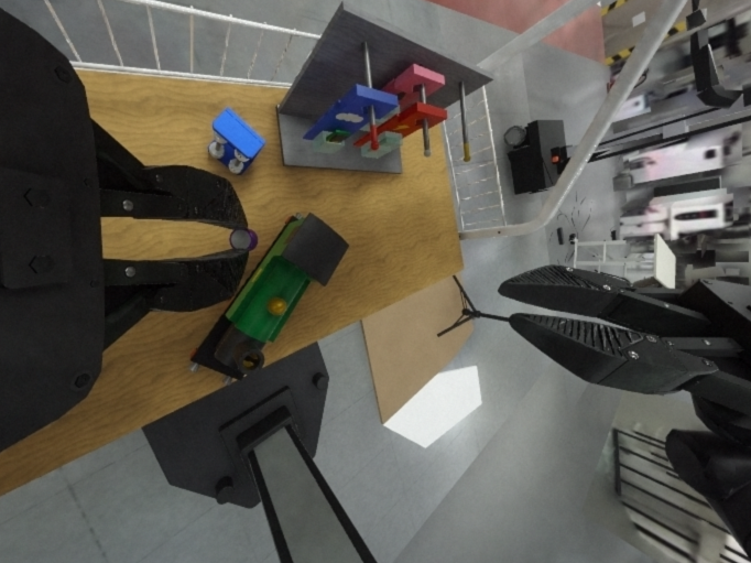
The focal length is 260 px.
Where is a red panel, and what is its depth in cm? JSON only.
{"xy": [396, 126], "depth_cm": 25.3}
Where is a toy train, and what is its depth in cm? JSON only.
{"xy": [204, 359], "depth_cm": 22.0}
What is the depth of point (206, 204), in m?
0.127
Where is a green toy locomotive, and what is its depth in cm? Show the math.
Pixel: (279, 285)
Endpoints: (228, 366), (328, 225)
Apparent size = √((328 - 228)² + (366 - 225)²) = 173 px
Actual size ≈ 13.6 cm
Distance from the camera = focal length × actual size / apparent size = 260 × 13.6 / 173 = 20.4 cm
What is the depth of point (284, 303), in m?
0.208
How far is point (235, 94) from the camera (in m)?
0.268
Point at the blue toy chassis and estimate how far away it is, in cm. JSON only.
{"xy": [238, 148], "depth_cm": 21.7}
